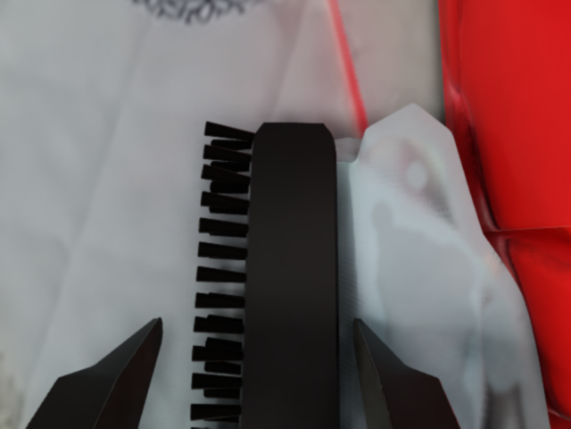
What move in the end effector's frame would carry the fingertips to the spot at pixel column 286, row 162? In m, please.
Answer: 0.008 m right, 0.040 m up and 0.018 m forward
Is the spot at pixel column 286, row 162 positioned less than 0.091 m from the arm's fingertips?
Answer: yes
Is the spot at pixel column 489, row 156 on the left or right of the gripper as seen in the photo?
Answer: right
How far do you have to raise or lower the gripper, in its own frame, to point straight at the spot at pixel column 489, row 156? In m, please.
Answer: 0.043 m up
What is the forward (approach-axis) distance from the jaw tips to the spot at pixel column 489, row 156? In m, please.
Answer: 0.013 m
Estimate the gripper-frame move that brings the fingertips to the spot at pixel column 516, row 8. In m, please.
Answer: 0.065 m right, 0.079 m up and 0.020 m forward
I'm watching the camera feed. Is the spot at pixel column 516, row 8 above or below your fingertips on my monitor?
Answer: above
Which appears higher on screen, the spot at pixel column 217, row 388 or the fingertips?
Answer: the fingertips
